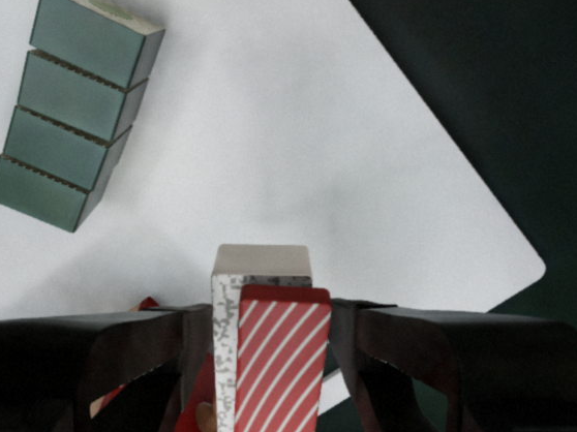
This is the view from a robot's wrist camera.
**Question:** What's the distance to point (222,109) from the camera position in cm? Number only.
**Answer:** 20.5

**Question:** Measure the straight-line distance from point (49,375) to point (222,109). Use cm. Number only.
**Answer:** 16.1

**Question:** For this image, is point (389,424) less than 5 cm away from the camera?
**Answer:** No

